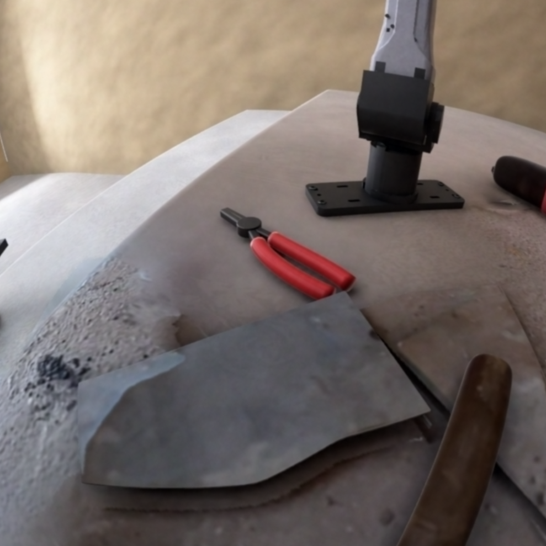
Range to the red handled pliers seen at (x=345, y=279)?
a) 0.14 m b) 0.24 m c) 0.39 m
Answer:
b
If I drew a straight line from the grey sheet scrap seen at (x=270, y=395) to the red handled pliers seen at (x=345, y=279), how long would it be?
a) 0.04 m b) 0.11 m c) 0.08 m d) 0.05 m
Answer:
b
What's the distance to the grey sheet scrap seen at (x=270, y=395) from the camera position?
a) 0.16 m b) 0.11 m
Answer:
a
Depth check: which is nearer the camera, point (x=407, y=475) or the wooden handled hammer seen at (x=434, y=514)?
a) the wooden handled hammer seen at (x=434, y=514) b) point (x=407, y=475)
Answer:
a
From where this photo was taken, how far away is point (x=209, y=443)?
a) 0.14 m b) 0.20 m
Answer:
a
